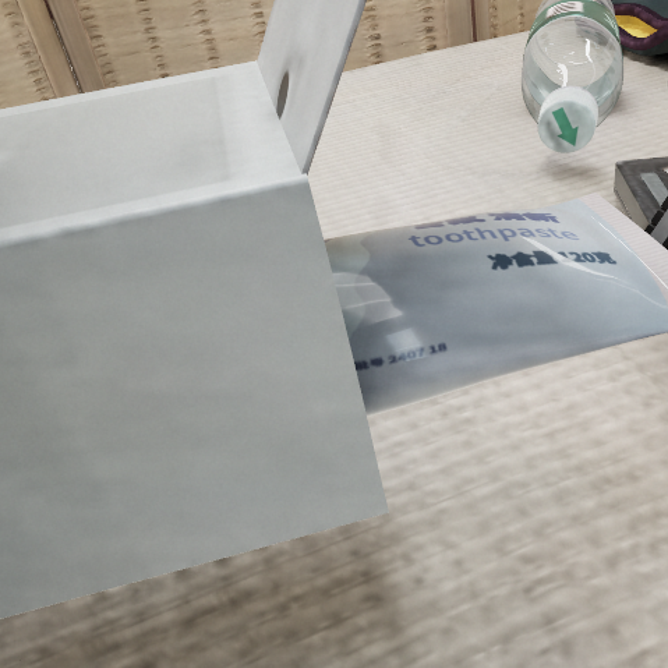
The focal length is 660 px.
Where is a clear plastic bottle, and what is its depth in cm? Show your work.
Pixel: (591, 34)
Endpoints: (523, 63), (623, 63)
Size in pixels = 623 - 523 = 100 px
True size ≈ 5.8 cm
Depth = focal length · true size / size in pixels = 660 · 5.8 / 100 = 38.3 cm
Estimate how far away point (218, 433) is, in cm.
10.4
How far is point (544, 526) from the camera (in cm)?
18.2
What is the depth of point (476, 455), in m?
0.206
